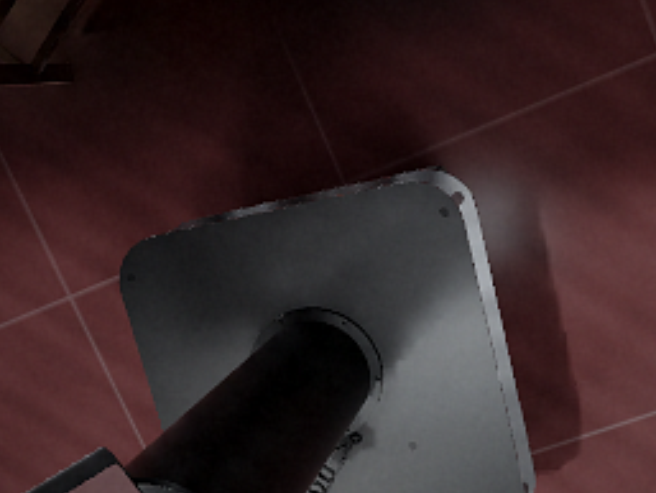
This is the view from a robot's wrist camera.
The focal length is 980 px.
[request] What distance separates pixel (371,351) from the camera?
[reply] It's about 1.42 m away.
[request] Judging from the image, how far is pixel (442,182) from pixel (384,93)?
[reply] It's about 0.31 m.
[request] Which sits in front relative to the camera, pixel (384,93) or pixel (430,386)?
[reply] Pixel (430,386), I think.
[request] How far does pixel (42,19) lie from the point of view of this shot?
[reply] That's 1.89 m.
